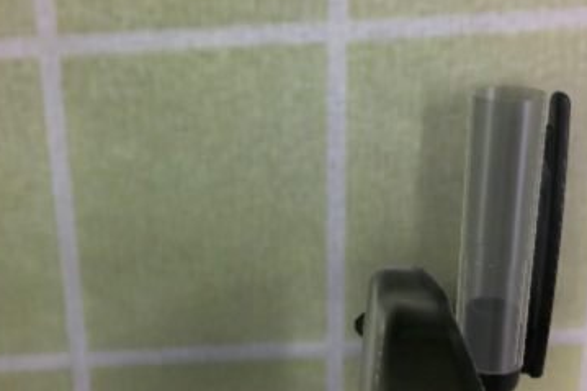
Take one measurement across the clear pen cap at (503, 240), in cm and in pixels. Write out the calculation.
Physical size: about 1.3 cm
Endpoints: (461, 238), (560, 245)
Size in the image = sqrt((560 - 461)^2 + (245 - 238)^2) = 99 px
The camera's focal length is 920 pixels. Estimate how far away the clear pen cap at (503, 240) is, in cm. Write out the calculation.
Distance = focal length * physical size / size in the image = 920 * 1.3 / 99 = 12.1 cm
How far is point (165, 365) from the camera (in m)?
0.141
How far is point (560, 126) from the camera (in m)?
0.121
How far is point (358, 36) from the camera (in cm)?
12.4
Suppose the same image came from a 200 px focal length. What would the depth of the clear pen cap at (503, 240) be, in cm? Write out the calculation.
Distance = focal length * physical size / size in the image = 200 * 1.3 / 99 = 2.6 cm
